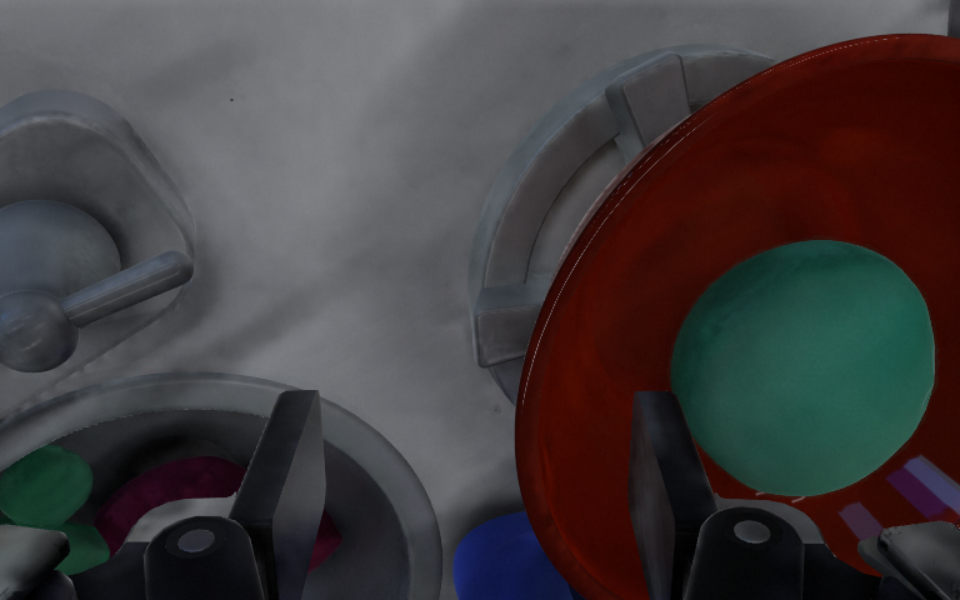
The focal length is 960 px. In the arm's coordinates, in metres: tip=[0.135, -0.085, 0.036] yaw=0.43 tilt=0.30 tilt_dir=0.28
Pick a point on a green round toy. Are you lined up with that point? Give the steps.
Green round toy: at (831, 404)
Where the gripper would land: (353, 212)
Offset right in the picture ≈ 0.096 m
Offset up in the picture ≈ -0.029 m
Picture right, in the arm's axes = (cos(yaw), sin(yaw)) = (cos(0.43), sin(0.43)) = (0.909, 0.417)
Picture up, in the arm's axes = (-sin(yaw), cos(yaw)) = (-0.417, 0.909)
Move = offset right × picture right + offset up × picture up = 0.096 × (0.909, 0.417) + (-0.029) × (-0.417, 0.909) = (0.099, 0.014) m
Goal = tip + move = (0.135, -0.085) + (0.099, 0.014) = (0.234, -0.071) m
Length of the move = √(0.099² + 0.014²) = 0.100 m
Lined up (within 0.02 m)? 0.100 ≥ 0.02, so no
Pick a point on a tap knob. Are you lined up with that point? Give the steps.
Tap knob: at (54, 296)
Where the gripper would land: (353, 212)
Offset right in the picture ≈ -0.069 m
Offset up in the picture ≈ 0.011 m (as if seen from straight overhead; perspective puts the point's pixel below the landing spot)
Picture right, in the arm's axes = (cos(yaw), sin(yaw)) = (cos(0.43), sin(0.43)) = (0.909, 0.417)
Picture up, in the arm's axes = (-sin(yaw), cos(yaw)) = (-0.417, 0.909)
Move = offset right × picture right + offset up × picture up = -0.069 × (0.909, 0.417) + 0.011 × (-0.417, 0.909) = (-0.067, -0.019) m
Goal = tip + move = (0.135, -0.085) + (-0.067, -0.019) = (0.068, -0.104) m
Length of the move = √((-0.067)² + (-0.019)²) = 0.070 m
Lined up (within 0.02 m)? 0.070 ≥ 0.02, so no
